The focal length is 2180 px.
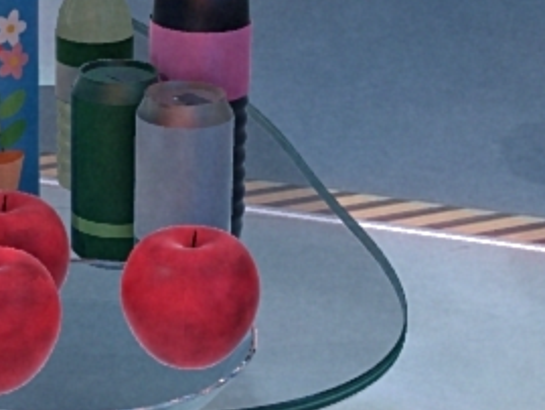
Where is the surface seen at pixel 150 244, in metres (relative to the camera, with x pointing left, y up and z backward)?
(0.065, -0.021, -1.174)

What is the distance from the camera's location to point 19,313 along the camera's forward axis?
3.679 ft

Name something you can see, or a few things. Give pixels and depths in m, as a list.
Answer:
- red apple (183, 309): 1.155 m

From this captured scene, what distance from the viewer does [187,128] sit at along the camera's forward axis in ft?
4.105

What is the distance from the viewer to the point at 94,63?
1324mm

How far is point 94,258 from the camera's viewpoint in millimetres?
1325

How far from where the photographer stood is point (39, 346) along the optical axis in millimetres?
1134

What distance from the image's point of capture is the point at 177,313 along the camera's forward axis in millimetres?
1156

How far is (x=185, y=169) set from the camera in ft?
4.134

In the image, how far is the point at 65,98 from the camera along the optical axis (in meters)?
1.422

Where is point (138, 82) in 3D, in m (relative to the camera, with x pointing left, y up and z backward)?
(0.079, 0.072, -1.291)
